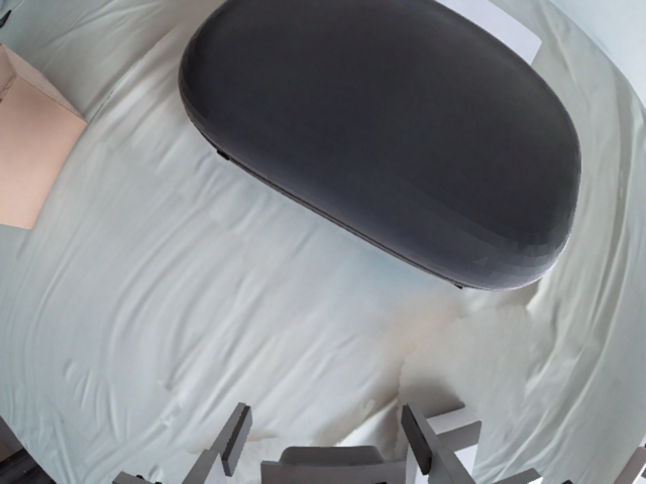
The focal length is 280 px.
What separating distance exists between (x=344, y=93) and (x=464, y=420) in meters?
0.259

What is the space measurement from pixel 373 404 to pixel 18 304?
418 millimetres

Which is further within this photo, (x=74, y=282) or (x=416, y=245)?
(x=74, y=282)

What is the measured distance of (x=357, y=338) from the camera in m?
0.211

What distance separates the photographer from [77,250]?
203mm

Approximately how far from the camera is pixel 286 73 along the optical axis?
4.65 inches

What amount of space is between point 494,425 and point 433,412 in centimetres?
8.5

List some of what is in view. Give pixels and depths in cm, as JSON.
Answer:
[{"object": "black zip case", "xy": [333, 110], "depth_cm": 11.8}]

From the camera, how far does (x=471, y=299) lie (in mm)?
218

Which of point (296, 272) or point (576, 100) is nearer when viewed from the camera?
point (296, 272)

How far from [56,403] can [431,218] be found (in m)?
0.425

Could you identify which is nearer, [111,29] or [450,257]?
[450,257]

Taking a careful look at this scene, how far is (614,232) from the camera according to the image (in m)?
0.231

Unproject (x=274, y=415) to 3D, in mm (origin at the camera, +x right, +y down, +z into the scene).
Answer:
(-41, 146, 203)

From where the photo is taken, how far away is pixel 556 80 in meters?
0.249

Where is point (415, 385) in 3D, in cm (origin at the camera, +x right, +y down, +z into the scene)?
(7.9, 12.3, 21.0)

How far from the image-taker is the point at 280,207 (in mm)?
216

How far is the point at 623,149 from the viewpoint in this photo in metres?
0.245
